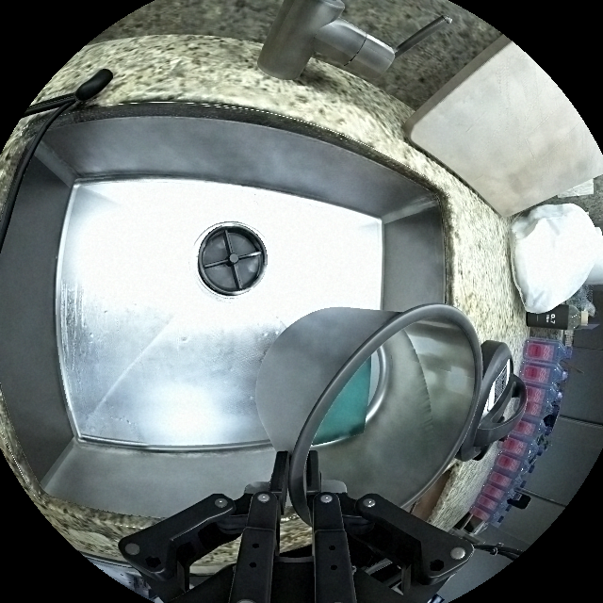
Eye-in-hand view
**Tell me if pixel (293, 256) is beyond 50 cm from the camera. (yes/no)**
No

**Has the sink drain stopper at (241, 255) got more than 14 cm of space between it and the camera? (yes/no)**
Yes

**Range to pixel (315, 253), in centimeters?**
34.4 cm

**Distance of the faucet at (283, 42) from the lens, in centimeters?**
10.5 cm

